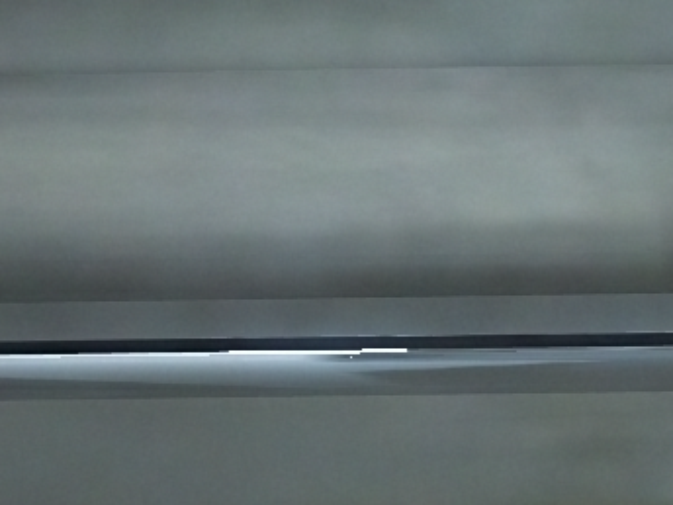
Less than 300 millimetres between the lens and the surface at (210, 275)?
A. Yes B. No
A. Yes
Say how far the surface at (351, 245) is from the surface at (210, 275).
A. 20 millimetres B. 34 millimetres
A. 20 millimetres
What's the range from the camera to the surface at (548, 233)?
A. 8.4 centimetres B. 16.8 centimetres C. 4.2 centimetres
B. 16.8 centimetres
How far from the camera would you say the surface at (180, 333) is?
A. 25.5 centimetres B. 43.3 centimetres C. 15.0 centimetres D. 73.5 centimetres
A. 25.5 centimetres
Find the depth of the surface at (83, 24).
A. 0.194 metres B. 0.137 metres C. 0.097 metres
A. 0.194 metres
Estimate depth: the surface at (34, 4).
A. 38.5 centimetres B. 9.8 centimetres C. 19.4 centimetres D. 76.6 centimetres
C. 19.4 centimetres
